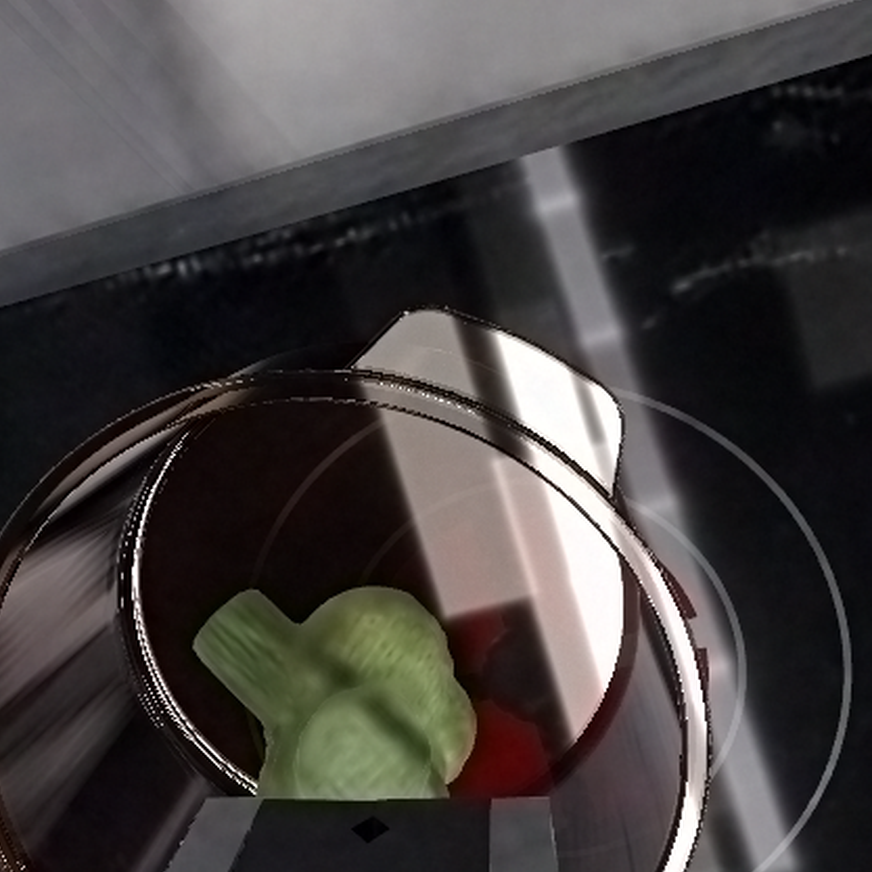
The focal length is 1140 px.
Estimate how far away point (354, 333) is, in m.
0.162
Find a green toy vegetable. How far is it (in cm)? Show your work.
Pixel: (350, 701)
Edges: (236, 696), (466, 692)
Size in pixels = √((466 - 236)² + (696 - 692)²) = 230 px
Physical size ≈ 3.1 cm
Depth = focal length × physical size / size in pixels = 1140 × 3.1 / 230 = 15.4 cm
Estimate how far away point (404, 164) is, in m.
0.157
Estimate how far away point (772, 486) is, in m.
0.161
